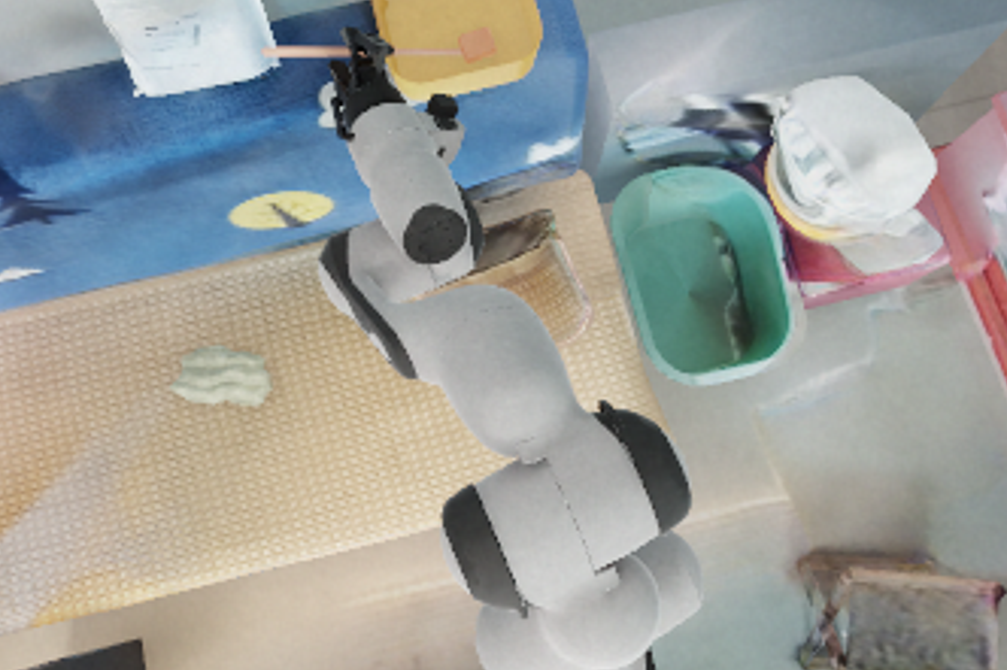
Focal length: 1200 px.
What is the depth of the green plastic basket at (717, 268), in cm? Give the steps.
True span ≈ 38.0 cm
Edge pixels: (678, 167), (738, 378)
Apparent span = sqrt((738 - 678)^2 + (378 - 167)^2) = 219 px
Depth = focal length * true span / apparent span = 1200 * 38.0 / 219 = 208.2 cm
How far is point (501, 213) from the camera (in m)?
1.930
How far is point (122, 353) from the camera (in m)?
1.894
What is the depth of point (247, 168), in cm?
165.5
